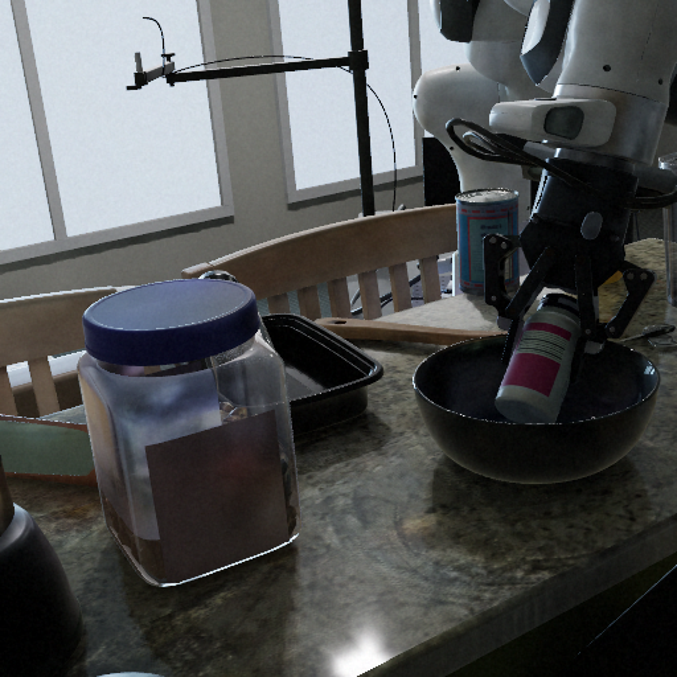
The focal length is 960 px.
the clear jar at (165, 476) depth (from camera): 59.4cm.
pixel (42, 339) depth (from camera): 102.2cm.
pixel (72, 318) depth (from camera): 102.8cm.
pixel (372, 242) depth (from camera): 123.9cm.
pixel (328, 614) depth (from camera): 58.8cm.
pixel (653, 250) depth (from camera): 126.2cm.
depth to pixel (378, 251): 124.6cm.
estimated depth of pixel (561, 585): 60.4cm.
